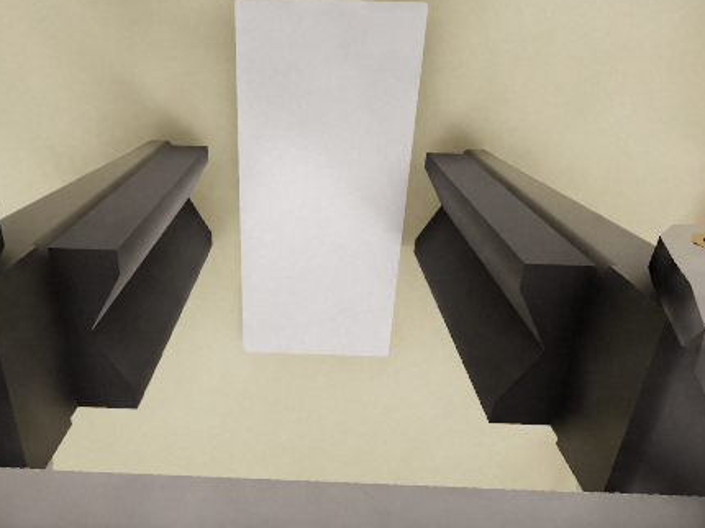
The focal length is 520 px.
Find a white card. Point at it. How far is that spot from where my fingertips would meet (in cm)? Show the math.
Where the fingertips would meet: at (314, 198), depth: about 11.0 cm
White card: at (299, 110), depth: about 10.0 cm
Forward = object depth - fingertip depth = 10.0 - 11.0 = -1.0 cm
Right of the fingertips: about -0.3 cm
Down from the fingertips: about -1.6 cm
Total distance = sqrt(forward^2 + right^2 + down^2) = sqrt((-1.0)^2 + (-0.3)^2 + (-1.6)^2) = 1.9 cm
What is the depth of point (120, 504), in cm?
2.6
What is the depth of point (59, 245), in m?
0.057
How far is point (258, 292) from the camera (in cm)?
11.7
